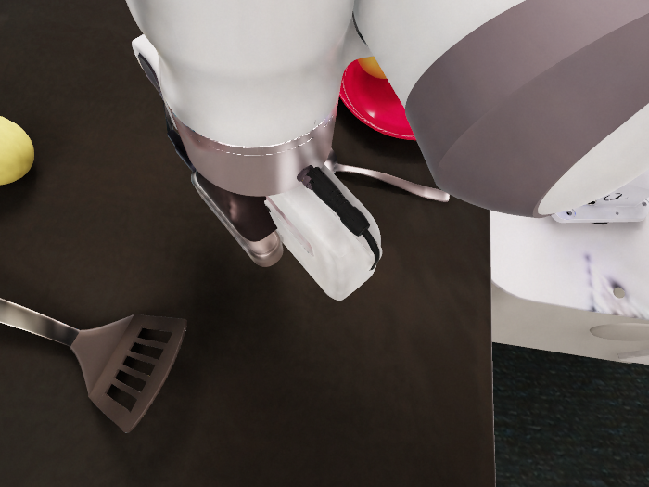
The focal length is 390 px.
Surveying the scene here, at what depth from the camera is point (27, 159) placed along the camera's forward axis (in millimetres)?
377

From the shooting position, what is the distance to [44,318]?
1.112ft

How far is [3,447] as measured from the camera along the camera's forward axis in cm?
31.6

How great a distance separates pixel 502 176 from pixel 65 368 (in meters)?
0.37

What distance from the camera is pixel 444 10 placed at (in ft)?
0.39

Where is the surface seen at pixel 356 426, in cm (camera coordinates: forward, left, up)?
(34.4, -2.8, -15.9)

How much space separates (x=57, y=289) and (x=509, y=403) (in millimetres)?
922

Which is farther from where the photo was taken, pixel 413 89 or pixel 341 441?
pixel 341 441

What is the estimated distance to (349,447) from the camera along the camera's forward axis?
337 mm

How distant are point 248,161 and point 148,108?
0.32m

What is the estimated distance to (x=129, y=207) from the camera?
0.40m

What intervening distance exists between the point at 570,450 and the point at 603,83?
105.3 cm

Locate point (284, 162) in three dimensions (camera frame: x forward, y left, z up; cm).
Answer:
(19.8, 2.0, 4.0)

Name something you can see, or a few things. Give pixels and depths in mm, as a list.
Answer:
- silver spoon (332,159): 439 mm

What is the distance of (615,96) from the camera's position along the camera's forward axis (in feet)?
0.32

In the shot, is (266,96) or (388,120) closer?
(266,96)

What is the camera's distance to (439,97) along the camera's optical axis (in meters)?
0.12

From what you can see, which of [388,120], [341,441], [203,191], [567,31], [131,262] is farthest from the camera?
[388,120]
